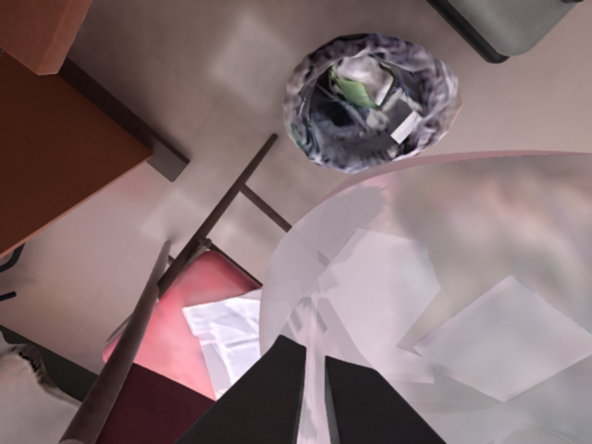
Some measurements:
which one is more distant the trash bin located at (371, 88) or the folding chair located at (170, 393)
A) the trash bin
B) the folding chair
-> A)
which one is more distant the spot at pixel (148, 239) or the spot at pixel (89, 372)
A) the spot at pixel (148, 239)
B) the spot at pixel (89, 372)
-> B)
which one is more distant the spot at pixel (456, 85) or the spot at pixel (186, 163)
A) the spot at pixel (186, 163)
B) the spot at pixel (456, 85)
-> A)
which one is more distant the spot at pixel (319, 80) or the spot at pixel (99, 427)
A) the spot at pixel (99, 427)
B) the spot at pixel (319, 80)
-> B)
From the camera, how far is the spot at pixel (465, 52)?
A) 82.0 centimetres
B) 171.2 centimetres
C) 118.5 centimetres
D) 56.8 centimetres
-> A)
